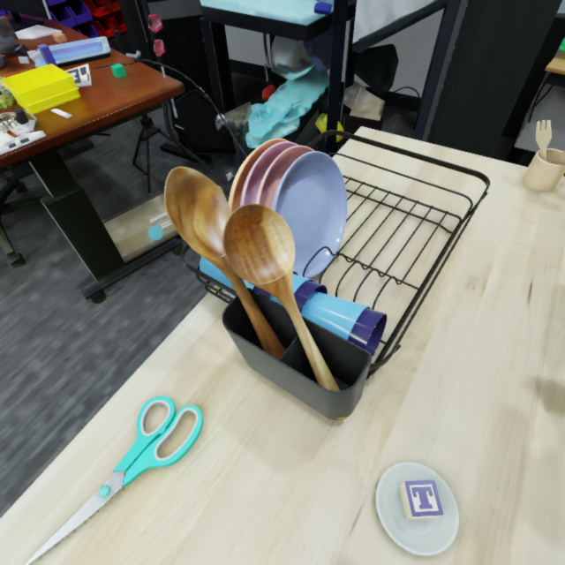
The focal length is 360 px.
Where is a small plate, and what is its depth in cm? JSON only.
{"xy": [435, 537], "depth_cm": 34.2}
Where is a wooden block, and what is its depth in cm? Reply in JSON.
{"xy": [425, 500], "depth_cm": 33.7}
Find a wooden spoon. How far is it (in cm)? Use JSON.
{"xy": [250, 228], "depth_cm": 33.9}
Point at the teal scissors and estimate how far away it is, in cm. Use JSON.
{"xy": [138, 463], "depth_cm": 39.0}
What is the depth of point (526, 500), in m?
0.363
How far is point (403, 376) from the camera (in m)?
0.452
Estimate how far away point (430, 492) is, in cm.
34.1
